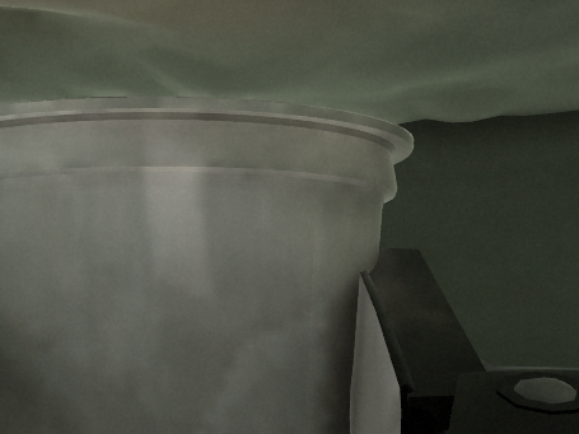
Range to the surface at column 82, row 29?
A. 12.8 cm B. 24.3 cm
A
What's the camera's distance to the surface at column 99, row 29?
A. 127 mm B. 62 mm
A
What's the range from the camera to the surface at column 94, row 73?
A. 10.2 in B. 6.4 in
B
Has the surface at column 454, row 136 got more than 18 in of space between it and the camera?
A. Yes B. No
B
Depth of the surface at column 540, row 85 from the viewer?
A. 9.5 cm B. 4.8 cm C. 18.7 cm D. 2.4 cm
C
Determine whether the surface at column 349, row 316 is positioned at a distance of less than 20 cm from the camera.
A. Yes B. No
A
